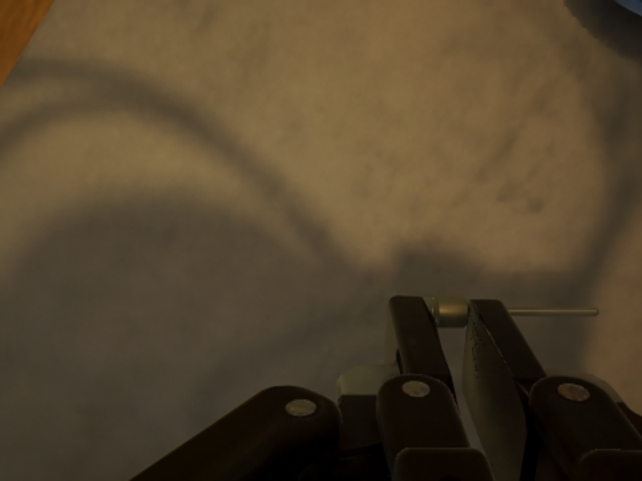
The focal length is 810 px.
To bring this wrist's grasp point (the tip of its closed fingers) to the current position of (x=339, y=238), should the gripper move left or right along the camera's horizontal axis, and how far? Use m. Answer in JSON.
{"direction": "left", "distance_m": 0.020}

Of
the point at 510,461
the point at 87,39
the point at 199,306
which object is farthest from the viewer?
the point at 199,306

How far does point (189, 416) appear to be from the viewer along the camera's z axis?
0.250 metres

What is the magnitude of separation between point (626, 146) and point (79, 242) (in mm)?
157

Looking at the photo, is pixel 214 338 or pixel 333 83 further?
pixel 214 338

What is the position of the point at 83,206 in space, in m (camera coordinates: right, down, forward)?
(-0.067, -0.010, 0.228)

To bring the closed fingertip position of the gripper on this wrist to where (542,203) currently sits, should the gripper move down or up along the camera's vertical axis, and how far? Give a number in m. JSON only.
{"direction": "up", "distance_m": 0.031}

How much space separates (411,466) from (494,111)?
14.6cm

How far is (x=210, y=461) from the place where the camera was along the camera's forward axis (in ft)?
0.347

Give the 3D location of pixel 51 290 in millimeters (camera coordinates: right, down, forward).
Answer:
(-79, 15, 235)

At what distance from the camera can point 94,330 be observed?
9.43 inches

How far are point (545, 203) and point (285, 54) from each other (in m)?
0.085

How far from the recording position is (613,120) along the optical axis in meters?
0.228

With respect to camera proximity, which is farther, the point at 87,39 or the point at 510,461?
the point at 87,39

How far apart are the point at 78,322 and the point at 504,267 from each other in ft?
0.417

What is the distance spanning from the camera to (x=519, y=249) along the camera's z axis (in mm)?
238

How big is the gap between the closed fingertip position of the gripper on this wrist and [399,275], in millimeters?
68

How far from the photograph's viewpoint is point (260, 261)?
23.5cm

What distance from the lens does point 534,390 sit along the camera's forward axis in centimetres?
12.8

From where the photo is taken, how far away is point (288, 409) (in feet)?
0.388

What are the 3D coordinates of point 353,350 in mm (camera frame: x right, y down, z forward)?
(10, 33, 246)

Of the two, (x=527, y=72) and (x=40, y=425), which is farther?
(x=40, y=425)

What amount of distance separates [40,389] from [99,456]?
0.029m

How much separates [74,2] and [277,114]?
0.199 ft

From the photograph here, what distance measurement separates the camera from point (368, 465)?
0.391ft

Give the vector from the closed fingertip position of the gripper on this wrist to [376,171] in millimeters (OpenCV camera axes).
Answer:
(-10, -40, 57)

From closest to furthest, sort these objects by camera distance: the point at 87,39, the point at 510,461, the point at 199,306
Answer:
the point at 510,461 → the point at 87,39 → the point at 199,306
